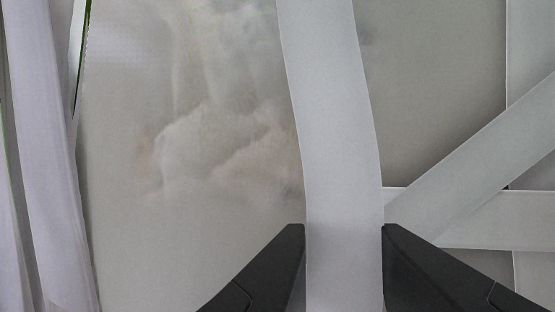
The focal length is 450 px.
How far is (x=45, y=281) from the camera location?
0.536 feet

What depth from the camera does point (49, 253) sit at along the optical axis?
6.50 inches

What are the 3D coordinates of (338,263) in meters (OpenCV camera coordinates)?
(0.014, 0.025, 0.105)

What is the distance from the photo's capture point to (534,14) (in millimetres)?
154

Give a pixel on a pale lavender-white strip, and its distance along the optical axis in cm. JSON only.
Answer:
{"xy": [27, 17], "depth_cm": 17.6}

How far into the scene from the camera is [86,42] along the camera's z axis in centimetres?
17.9

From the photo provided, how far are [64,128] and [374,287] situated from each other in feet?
0.430

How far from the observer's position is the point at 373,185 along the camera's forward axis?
0.104 metres

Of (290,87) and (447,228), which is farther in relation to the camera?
(447,228)

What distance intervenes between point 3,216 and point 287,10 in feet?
0.442

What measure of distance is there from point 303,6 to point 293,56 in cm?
1.3

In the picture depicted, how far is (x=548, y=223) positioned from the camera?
0.480 feet

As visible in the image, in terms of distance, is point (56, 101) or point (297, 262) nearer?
point (297, 262)

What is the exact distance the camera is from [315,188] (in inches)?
4.22

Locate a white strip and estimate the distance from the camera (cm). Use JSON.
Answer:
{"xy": [347, 211], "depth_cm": 10.5}

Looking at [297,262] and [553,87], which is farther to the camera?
[553,87]

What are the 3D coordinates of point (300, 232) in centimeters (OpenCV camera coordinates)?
(0.5, 1.7, 9.9)

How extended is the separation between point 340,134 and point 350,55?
0.064ft

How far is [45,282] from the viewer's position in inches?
6.43
